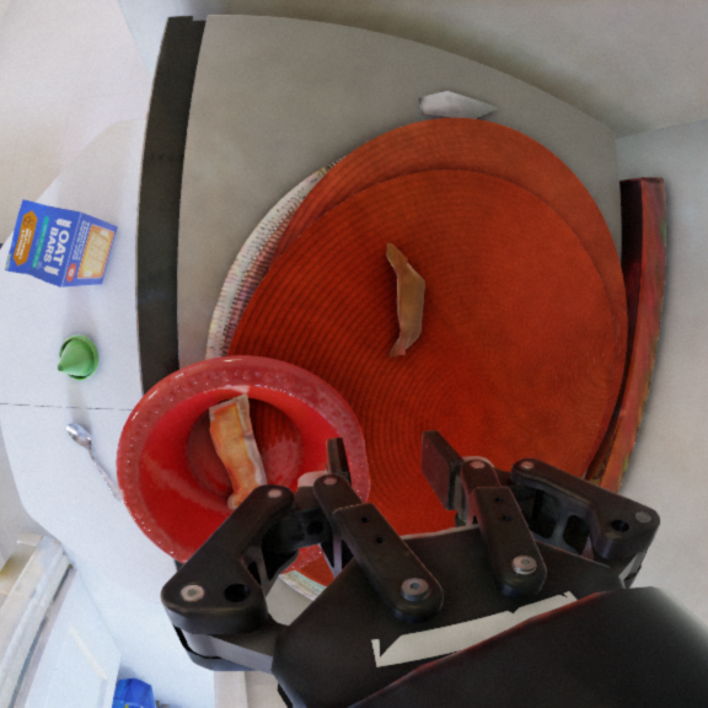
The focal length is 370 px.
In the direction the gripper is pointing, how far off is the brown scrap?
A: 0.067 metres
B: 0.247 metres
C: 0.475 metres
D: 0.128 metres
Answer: A
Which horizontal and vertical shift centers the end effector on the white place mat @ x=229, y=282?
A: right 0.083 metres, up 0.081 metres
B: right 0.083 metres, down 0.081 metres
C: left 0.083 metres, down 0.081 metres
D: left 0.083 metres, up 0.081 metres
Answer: D
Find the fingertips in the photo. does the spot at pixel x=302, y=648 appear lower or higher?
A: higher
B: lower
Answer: B
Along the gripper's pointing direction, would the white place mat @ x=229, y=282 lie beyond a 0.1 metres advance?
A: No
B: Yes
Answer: A
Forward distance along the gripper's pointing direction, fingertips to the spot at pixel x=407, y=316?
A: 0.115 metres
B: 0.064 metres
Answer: B
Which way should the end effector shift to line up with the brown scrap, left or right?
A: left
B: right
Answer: B
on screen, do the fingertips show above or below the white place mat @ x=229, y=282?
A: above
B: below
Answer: B
